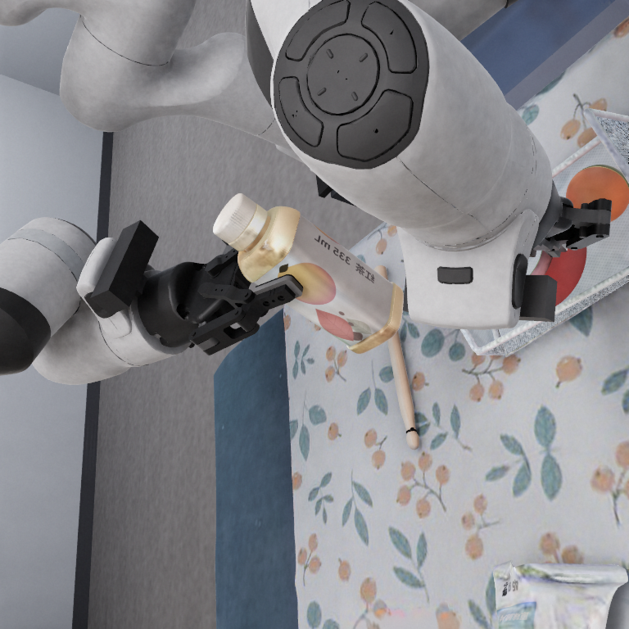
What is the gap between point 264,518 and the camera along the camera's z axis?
95.9 centimetres

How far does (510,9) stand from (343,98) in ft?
2.06

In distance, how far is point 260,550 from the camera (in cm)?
95.0

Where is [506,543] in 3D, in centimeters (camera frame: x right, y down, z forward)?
(17.5, 20.8, 60.7)

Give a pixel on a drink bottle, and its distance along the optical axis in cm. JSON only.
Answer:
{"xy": [342, 294], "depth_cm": 56.3}

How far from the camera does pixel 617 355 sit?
554mm

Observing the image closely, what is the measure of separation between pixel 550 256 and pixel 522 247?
0.630 ft

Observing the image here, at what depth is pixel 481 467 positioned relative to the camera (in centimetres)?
64.9

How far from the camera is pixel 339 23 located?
26.6 centimetres

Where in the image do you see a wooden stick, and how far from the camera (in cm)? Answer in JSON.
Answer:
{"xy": [403, 399], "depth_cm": 74.0}

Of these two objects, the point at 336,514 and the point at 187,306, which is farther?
the point at 336,514

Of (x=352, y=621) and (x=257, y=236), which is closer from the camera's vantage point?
(x=257, y=236)

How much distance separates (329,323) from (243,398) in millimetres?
524

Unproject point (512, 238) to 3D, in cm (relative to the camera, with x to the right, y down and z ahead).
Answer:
(10.8, -4.2, 36.6)

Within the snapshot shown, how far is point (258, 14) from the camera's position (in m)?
0.34

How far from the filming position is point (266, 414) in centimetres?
101.1

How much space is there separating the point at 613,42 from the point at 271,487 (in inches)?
27.32

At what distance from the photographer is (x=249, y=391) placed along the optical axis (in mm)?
1071

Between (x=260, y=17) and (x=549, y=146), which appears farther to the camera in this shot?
(x=549, y=146)
